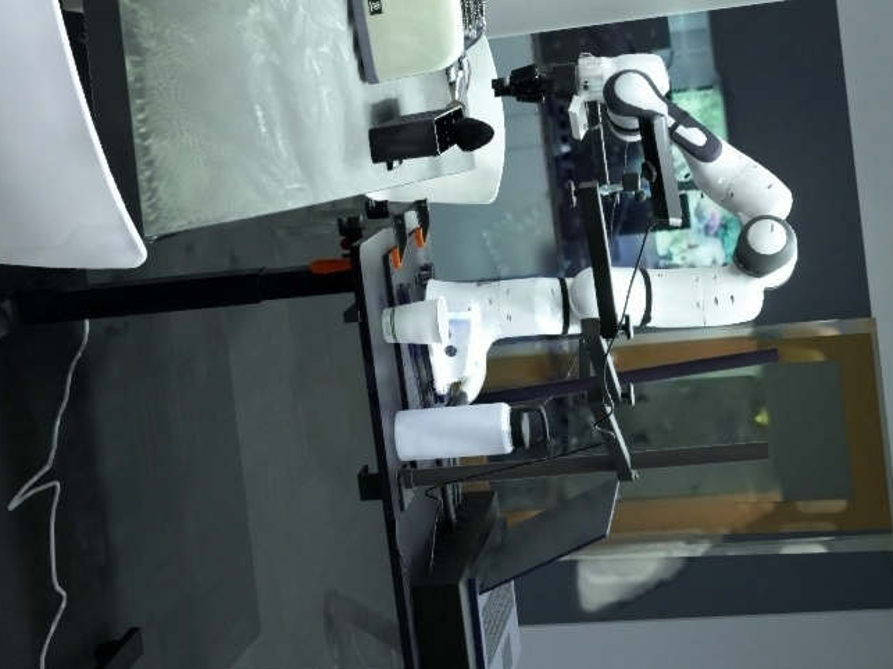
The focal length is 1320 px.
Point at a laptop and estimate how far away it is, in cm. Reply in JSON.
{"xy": [556, 542], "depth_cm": 252.1}
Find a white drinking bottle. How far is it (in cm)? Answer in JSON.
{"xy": [488, 426], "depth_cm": 238.0}
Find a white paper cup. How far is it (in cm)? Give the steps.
Location: (400, 324)
Edge pixels: (381, 320), (448, 320)
Apparent size = 448 - 381 = 67 px
Real size ~ 13.0 cm
Distance = focal length * real size / apparent size = 1320 * 13.0 / 67 = 256.1 cm
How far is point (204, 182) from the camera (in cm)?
143.6
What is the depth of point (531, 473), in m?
2.367
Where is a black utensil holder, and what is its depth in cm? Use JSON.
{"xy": [406, 135], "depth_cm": 212.3}
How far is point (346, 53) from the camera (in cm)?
206.4
